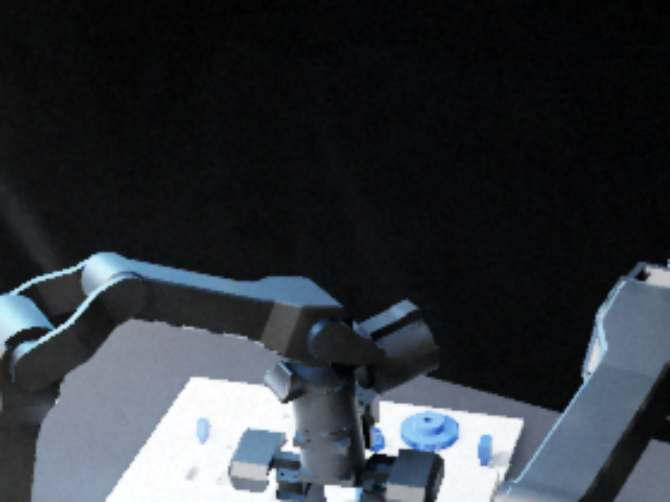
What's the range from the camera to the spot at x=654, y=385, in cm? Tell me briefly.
Looks like 84.9 centimeters.
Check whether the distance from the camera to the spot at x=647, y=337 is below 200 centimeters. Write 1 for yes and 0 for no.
1
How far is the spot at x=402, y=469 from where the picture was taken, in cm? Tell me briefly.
Approximately 129.1 centimeters.
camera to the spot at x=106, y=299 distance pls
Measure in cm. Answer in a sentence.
The camera is 108.8 centimeters from the spot at x=106, y=299.
